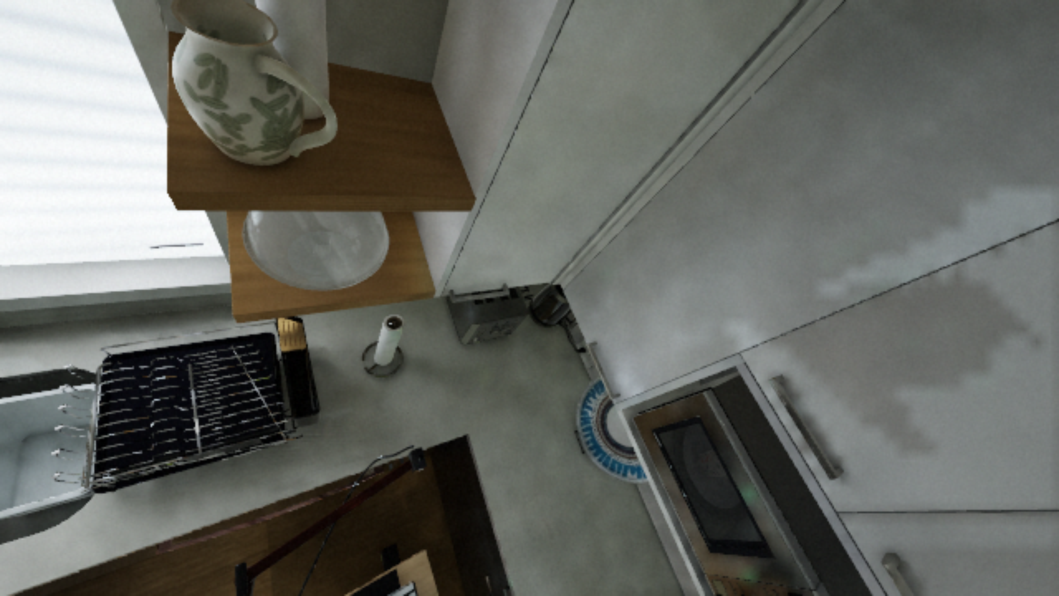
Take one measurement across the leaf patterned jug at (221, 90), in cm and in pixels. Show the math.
Physical span ≈ 12.7 cm
Opposite edges: (189, 112), (278, 53)
Apparent span = √((278 - 189)² + (112 - 53)²) = 107 px
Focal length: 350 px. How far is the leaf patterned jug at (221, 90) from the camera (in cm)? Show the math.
Depth = focal length · physical span / apparent span = 350 · 12.7 / 107 = 41.5 cm
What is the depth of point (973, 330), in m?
0.454
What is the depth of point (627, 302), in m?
0.939
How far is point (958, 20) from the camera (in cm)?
43.3
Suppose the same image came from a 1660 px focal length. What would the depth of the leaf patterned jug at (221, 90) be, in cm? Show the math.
Depth = focal length · physical span / apparent span = 1660 · 12.7 / 107 = 197.0 cm
